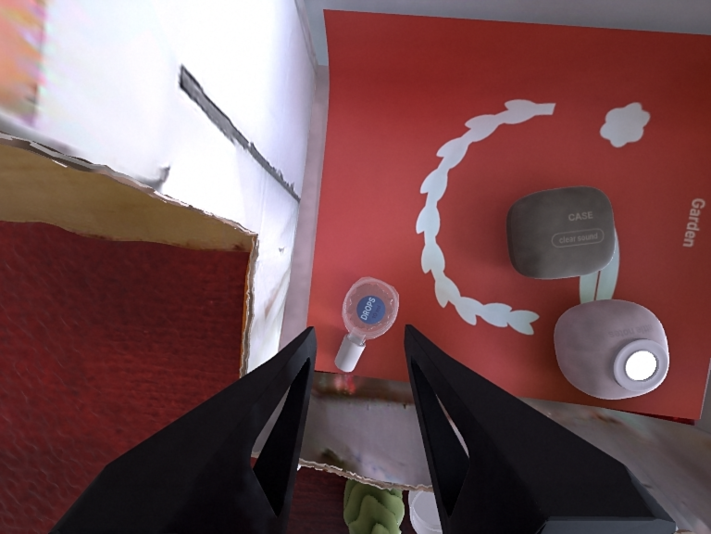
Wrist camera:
Q1. So which is further, the point at 646,302 or the small rounded case at 557,232?
a. the small rounded case at 557,232
b. the point at 646,302
A1. b.

Q2. The point at 647,355 vs the point at 290,358: is the first one nearer the camera?
a. No
b. Yes
A2. a.

Q3. Is the clear eye drop bottle at 380,304 nearer than 60 mm to the camera or not?
a. Yes
b. No
A3. b.

Q4. Estimate how far from the lens the point at 304,287 is.
a. 76 mm
b. 263 mm
c. 141 mm
A4. c.

Q5. Depth estimate for the point at 494,203, please.
a. 208 mm
b. 134 mm
A5. b.

